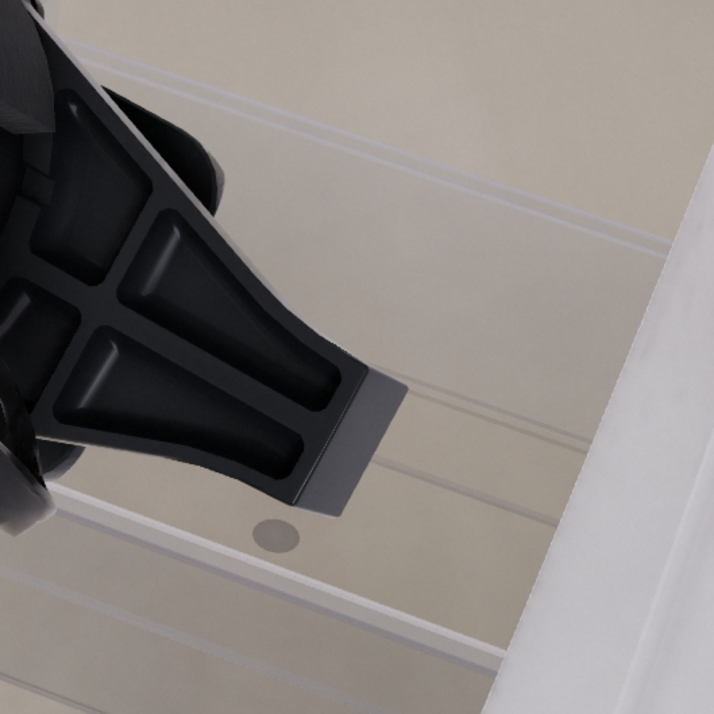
<question>From the camera, how far is the point at 269,410? In m, please.</question>
<answer>0.296 meters</answer>
<question>Which of the point at 145,142 or the point at 14,524 is the shorter distance from the camera?</question>
<answer>the point at 14,524</answer>
<question>Quick check: how far is the point at 676,257 from the point at 14,524? In m, please.</question>
<answer>0.233 meters</answer>
<question>Let me know whether the point at 676,257 is farther from the camera than 0.3 meters.</question>
<answer>yes</answer>
<question>I need to know which of the point at 675,566 and the point at 136,253 is farther from the camera.</question>
<answer>the point at 675,566</answer>
<question>Camera-to-point at 558,18 range? In m, please.</question>
<answer>0.977 meters</answer>
<question>Distance from the point at 558,18 to the point at 145,142? In m, please.</question>
<answer>0.685 meters</answer>
